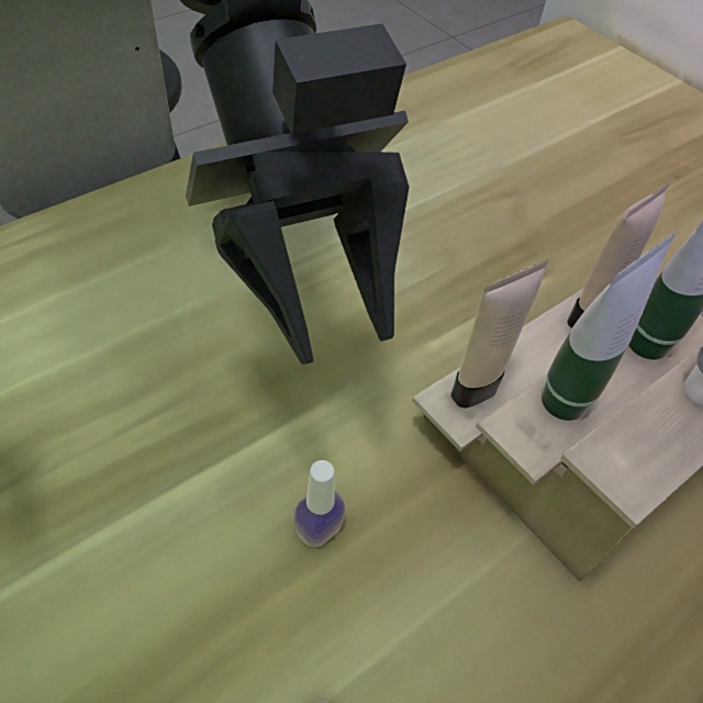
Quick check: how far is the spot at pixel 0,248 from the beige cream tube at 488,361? 43.0 cm
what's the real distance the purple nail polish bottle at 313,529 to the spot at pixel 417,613 8.3 cm
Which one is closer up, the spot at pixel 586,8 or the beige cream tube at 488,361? the beige cream tube at 488,361
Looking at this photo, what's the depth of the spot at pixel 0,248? 58.9 cm
